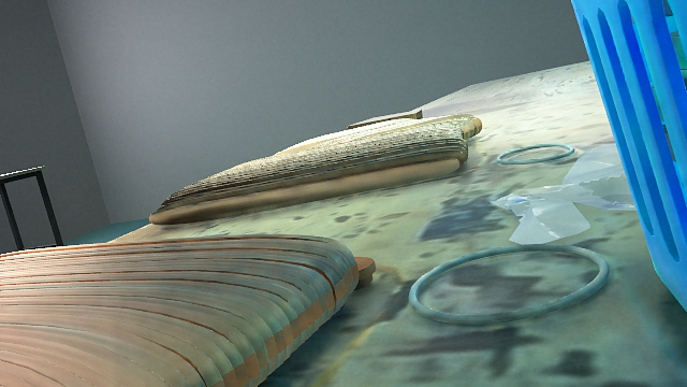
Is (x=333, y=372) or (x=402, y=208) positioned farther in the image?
(x=402, y=208)

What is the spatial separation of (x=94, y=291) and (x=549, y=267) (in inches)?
4.99

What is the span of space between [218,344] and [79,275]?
0.09 metres

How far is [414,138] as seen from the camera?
1.340 feet

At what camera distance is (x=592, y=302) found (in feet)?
0.45

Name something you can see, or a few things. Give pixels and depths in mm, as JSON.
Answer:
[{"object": "crumpled plastic film", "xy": [537, 216], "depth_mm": 197}]

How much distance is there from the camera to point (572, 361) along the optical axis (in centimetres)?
11.4

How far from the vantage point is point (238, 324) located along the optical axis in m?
0.12

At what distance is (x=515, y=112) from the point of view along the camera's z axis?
26.10 inches

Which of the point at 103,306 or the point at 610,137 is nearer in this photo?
the point at 103,306

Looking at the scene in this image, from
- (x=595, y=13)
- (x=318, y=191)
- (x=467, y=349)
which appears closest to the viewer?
(x=595, y=13)

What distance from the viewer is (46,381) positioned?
104 mm

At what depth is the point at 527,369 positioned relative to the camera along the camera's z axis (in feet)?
0.38

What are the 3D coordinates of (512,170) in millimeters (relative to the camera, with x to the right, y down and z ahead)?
(94, -13, 323)

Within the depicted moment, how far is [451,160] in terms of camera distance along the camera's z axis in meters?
0.34

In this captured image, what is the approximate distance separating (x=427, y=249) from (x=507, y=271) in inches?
1.66

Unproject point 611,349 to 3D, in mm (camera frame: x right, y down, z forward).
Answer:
(53, 31, 115)

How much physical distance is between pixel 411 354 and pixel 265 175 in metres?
0.26
